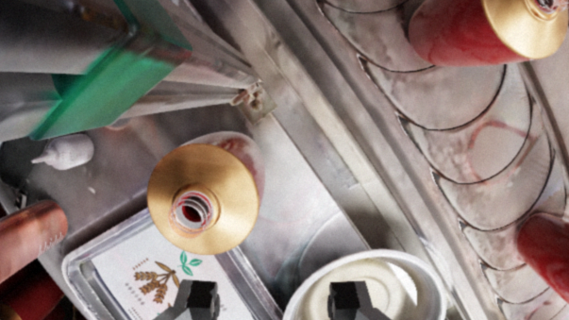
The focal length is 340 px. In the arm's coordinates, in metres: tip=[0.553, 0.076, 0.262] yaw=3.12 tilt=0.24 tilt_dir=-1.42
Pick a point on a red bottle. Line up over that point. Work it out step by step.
Red bottle: pixel (558, 250)
Spot straight below the gripper: (286, 166)
Error right in the picture ≈ 0.301 m
Error up in the picture ≈ -0.069 m
Picture right, in the arm's axes = (cos(yaw), sin(yaw)) = (cos(3.12), sin(3.12)) = (-1.000, 0.022)
Picture up, in the arm's axes = (-sin(yaw), cos(yaw)) = (-0.022, -1.000)
Move = error right · picture right + error up · picture up = 0.301 · (-1.000, 0.022) + (-0.069) · (-0.022, -1.000) = (-0.299, 0.076) m
New position = tip + move = (0.553, 0.076) + (-0.299, 0.076) = (0.254, 0.152) m
Distance to move = √((-0.299)² + 0.076²) = 0.309 m
Lined up already (within 0.02 m)? 0.309 ≥ 0.02, so no
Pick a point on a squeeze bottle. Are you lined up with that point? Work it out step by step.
Squeeze bottle: pixel (69, 150)
Spot straight below the gripper: (286, 166)
Error right in the picture ≈ -0.238 m
Error up in the picture ≈ 0.029 m
Picture right, in the arm's axes = (cos(yaw), sin(yaw)) = (cos(3.12), sin(3.12)) = (-1.000, 0.022)
Picture up, in the arm's axes = (-sin(yaw), cos(yaw)) = (-0.022, -1.000)
Move = error right · picture right + error up · picture up = -0.238 · (-1.000, 0.022) + 0.029 · (-0.022, -1.000) = (0.237, -0.034) m
New position = tip + move = (0.553, 0.076) + (0.237, -0.034) = (0.790, 0.042) m
Distance to move = √(0.237² + (-0.034)²) = 0.239 m
Lined up (within 0.02 m)? 0.239 ≥ 0.02, so no
